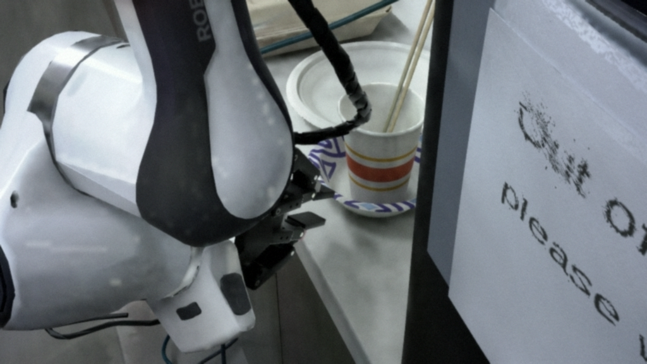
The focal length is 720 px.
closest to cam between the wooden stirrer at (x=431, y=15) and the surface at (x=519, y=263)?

surface at (x=519, y=263)

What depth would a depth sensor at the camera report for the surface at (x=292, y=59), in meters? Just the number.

0.994

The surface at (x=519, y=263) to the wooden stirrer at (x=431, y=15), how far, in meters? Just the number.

0.446

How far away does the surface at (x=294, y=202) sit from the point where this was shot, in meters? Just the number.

0.614

